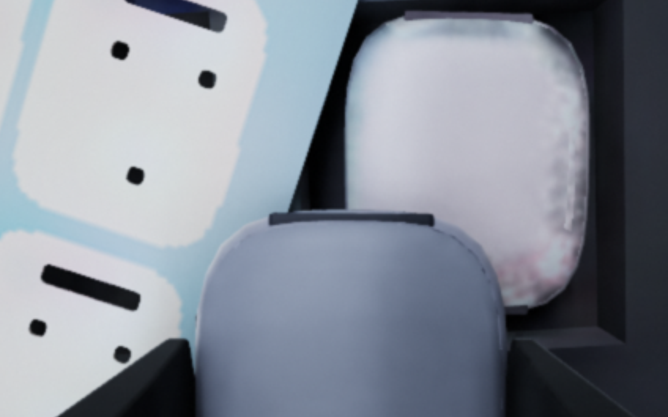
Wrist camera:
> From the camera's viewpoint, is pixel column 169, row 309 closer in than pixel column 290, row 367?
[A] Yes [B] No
B
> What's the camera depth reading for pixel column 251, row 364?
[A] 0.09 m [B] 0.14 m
A
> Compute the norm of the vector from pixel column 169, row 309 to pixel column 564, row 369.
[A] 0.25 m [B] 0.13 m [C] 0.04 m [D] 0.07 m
D
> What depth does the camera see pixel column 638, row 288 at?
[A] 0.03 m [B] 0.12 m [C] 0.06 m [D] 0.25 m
B
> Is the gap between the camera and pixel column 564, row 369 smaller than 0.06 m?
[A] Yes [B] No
B
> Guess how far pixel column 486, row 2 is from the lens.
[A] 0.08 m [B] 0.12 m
B
